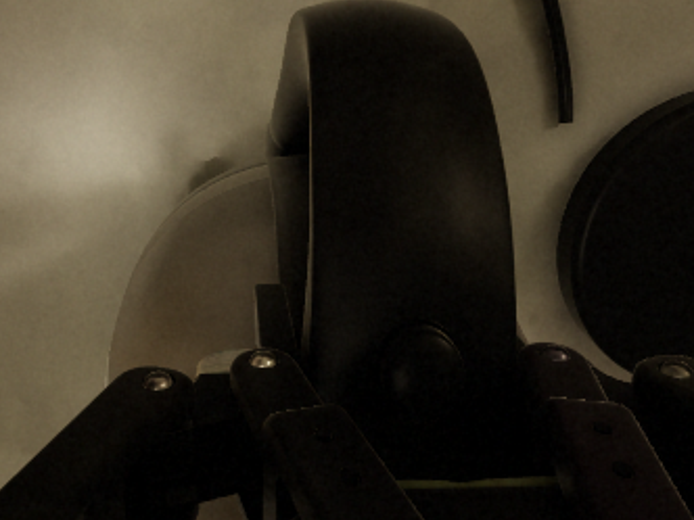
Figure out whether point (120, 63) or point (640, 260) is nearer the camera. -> Point (120, 63)
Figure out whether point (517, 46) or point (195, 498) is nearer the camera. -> Point (195, 498)
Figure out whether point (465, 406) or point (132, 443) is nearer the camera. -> Point (132, 443)
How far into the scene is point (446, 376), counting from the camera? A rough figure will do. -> 12 cm
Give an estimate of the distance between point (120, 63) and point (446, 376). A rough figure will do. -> 26 cm
